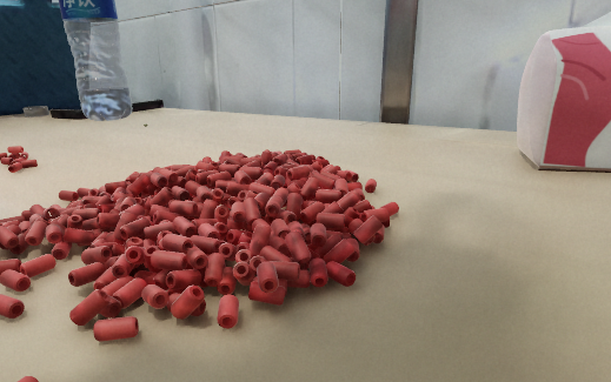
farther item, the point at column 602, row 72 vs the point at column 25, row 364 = point at column 602, row 72
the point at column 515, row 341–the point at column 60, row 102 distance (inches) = 33.0
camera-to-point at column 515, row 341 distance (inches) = 4.2
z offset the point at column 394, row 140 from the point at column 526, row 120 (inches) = 3.8
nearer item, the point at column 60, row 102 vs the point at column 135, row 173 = point at column 135, row 173
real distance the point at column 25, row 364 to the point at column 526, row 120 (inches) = 11.2
